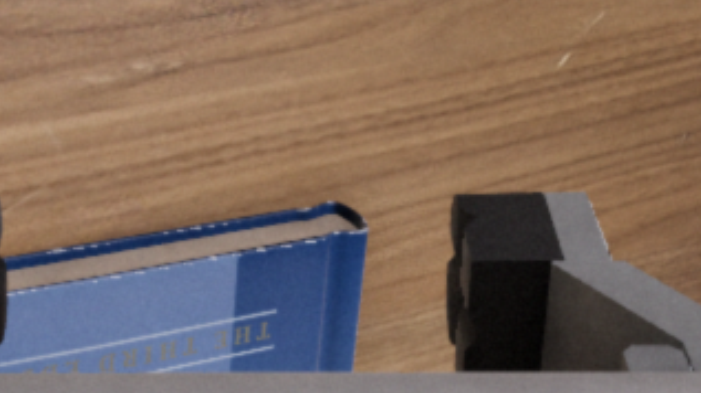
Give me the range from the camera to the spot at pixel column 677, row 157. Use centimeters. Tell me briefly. Its depth is about 60 cm.
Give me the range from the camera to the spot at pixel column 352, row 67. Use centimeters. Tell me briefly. Its depth is about 51 cm.
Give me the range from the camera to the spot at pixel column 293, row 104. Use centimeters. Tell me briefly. Its depth is about 51 cm.
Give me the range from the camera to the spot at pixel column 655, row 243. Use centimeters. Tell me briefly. Its depth is about 62 cm.
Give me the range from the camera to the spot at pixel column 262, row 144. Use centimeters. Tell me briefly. Its depth is about 51 cm.
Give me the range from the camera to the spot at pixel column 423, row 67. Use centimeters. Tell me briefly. Its depth is about 53 cm.
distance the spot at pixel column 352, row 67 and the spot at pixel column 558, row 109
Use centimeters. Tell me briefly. Best guess: 9 cm.
